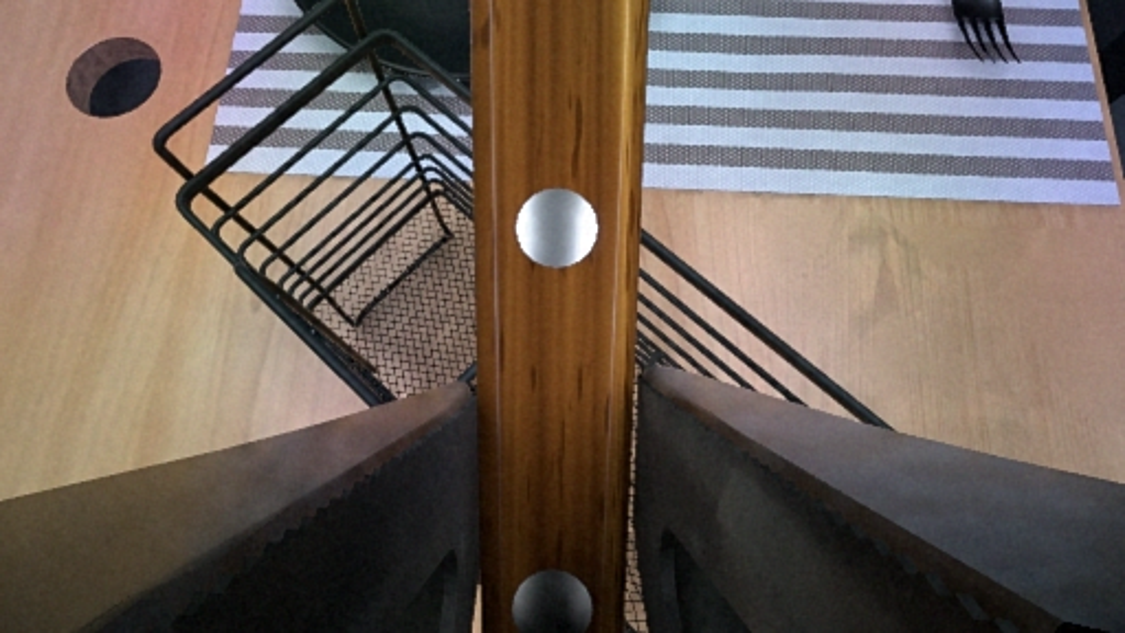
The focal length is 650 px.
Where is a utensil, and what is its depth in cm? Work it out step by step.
Pixel: (578, 229)
Edges: (474, 316), (636, 316)
Apparent span = 636 − 474 = 162 px
True span ≈ 1.5 cm
Depth = focal length × true span / apparent span = 650 × 1.5 / 162 = 6.0 cm
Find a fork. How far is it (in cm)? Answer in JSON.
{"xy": [970, 9], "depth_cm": 34.1}
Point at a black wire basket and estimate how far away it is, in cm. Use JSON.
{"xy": [295, 321], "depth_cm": 14.5}
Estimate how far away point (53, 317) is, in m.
0.302
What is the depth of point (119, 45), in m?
0.351
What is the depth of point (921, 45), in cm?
33.8
